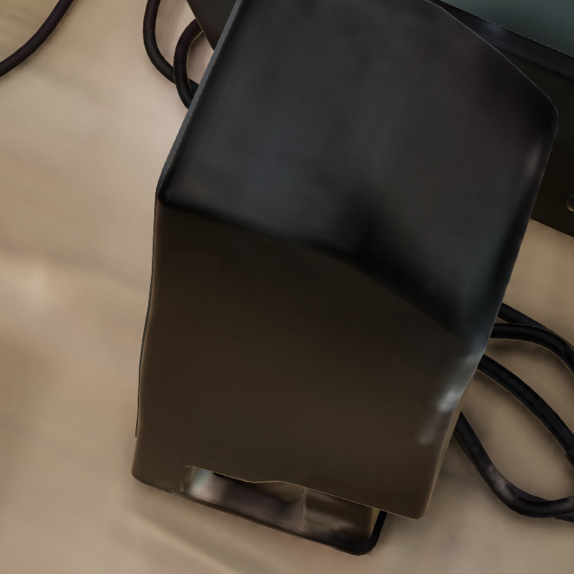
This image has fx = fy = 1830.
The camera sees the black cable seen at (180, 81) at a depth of 0.50 m.
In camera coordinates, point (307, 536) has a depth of 0.44 m.
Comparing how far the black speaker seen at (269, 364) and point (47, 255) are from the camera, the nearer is the black speaker seen at (269, 364).
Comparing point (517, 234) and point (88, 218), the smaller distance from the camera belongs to point (517, 234).
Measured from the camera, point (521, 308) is 0.47 m away.
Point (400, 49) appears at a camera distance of 0.32 m.
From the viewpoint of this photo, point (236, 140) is 0.31 m away.
